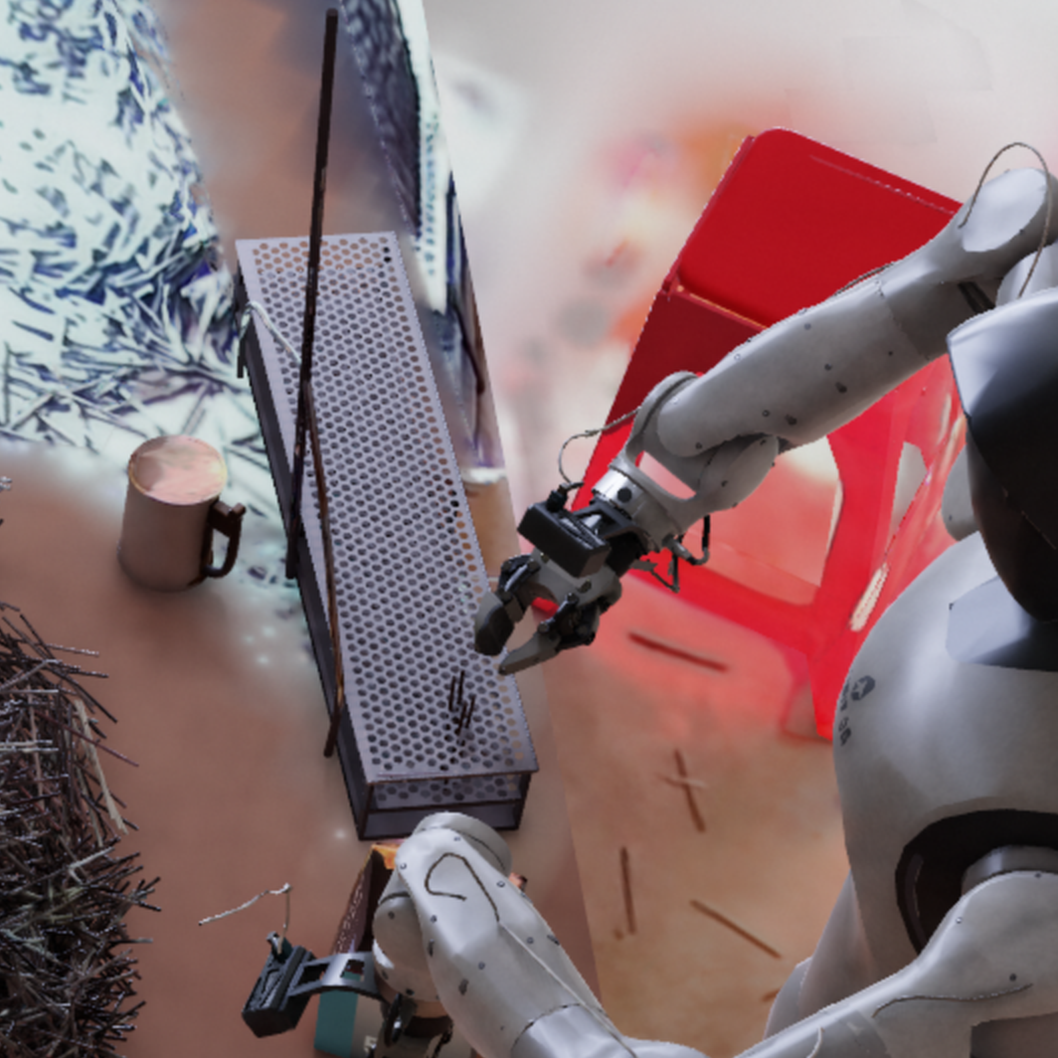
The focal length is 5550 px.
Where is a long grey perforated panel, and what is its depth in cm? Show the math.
Position in the image: (371, 656)
Edge pixels: (267, 460), (444, 413)
Size in pixels = √((444 − 267)² + (460 − 413)²) = 183 px
True size ≈ 16.3 cm
Distance = focal length × true size ÷ size in pixels = 5550 × 16.3 ÷ 183 = 494.3 cm
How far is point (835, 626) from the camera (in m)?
5.256
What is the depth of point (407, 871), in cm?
389.5
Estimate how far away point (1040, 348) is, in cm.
367.3
